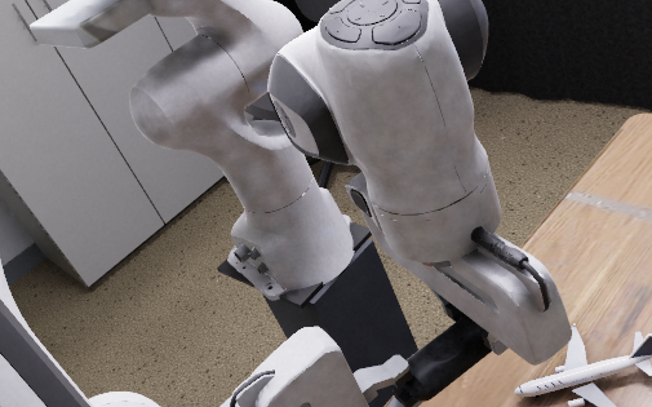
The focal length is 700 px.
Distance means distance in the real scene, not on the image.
how far between the point at x=38, y=346 and the point at x=480, y=319
Use a full sentence.
Answer:
The distance of the point at x=38, y=346 from the point at x=480, y=319 is about 305 millimeters.
I want to know how far the white toy airplane at x=575, y=361 is from the point at x=438, y=128. Use a full sentence.
Answer:
The 3D distance between the white toy airplane at x=575, y=361 and the point at x=438, y=128 comes to 443 millimeters.
Please identify which of the white toy airplane at x=575, y=361 and the point at x=155, y=346 is nearest the camera. Use a full sentence.
Answer:
The white toy airplane at x=575, y=361 and the point at x=155, y=346 differ in depth, and the closer of them is the white toy airplane at x=575, y=361.
How far is the point at x=651, y=339 located from the point at x=363, y=293? Use a full sentence.
Answer:
The actual distance between the point at x=651, y=339 and the point at x=363, y=293 is close to 452 millimeters.
Is the camera closer to the point at x=515, y=211 than to the point at x=438, y=128?
Answer:
Nope
I need to know which of the point at x=38, y=346 and the point at x=480, y=319 is farther from the camera. Use a full sentence.
Answer:
Between the point at x=38, y=346 and the point at x=480, y=319, the one lying at greater depth is the point at x=480, y=319.
Give me the direct distance from the point at x=515, y=211 to the point at x=155, y=346. Use a full sentence.
Answer:
The point at x=515, y=211 and the point at x=155, y=346 sit about 1298 millimeters from each other.
depth of the point at x=363, y=293
Use a full sentence.
Answer:
The estimated depth of the point at x=363, y=293 from the camera is 1078 millimeters.
